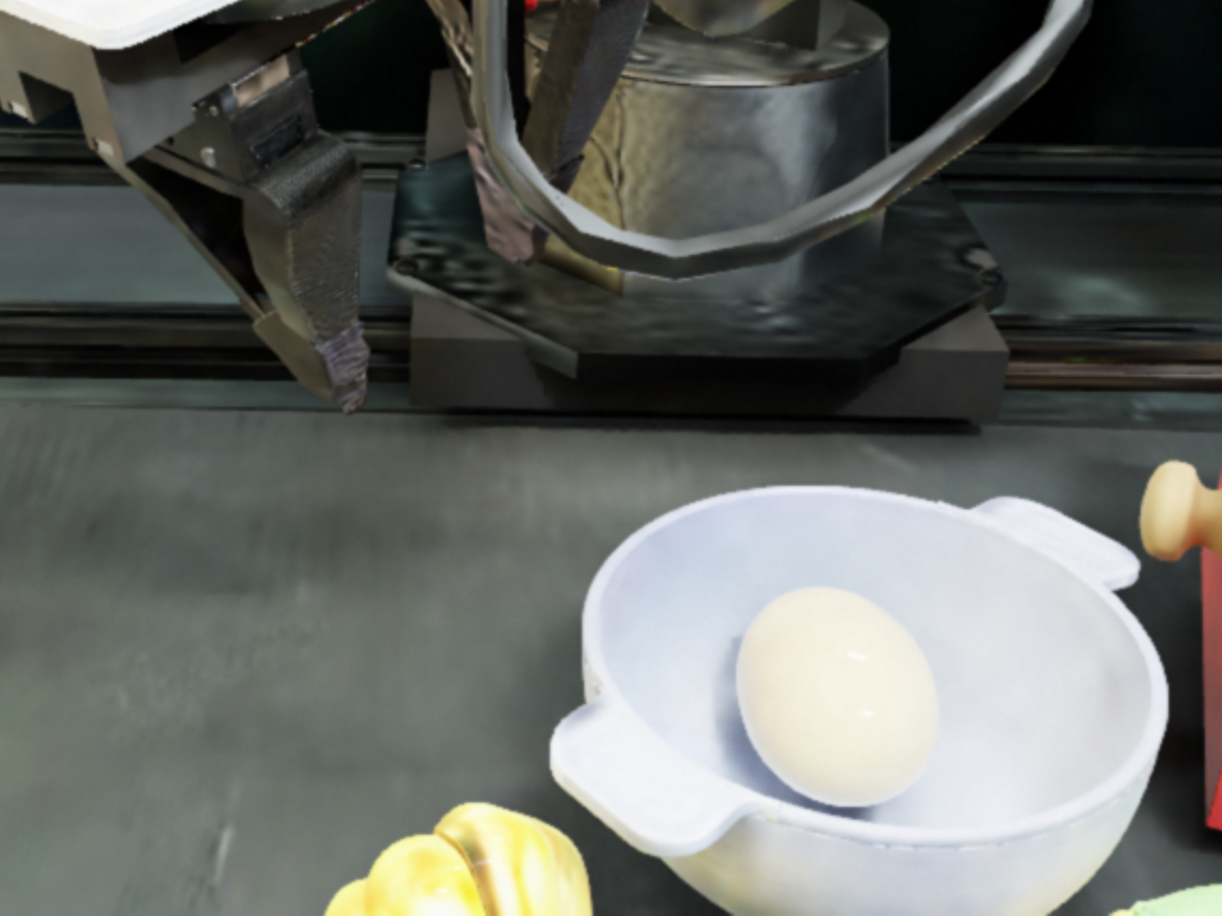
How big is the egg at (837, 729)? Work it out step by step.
Real span ≈ 4.8 cm
Edge pixels: (837, 589), (837, 806)
Span in pixels = 806 - 589 = 217 px
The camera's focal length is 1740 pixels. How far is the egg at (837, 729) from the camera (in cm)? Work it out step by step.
Depth = focal length * real span / span in pixels = 1740 * 4.8 / 217 = 38.5 cm
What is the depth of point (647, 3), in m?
0.365
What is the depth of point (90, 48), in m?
0.269
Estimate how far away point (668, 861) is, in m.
0.352
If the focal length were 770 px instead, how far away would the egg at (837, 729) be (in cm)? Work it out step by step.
Depth = focal length * real span / span in pixels = 770 * 4.8 / 217 = 17.0 cm
